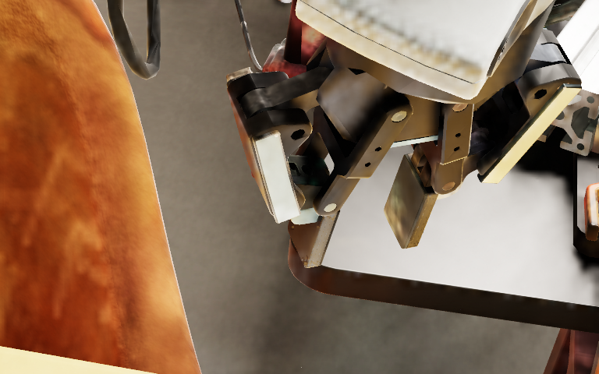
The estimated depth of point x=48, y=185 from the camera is 1090 millimetres.
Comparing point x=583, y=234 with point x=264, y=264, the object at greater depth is point x=264, y=264.
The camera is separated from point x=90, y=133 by 1065 millimetres.
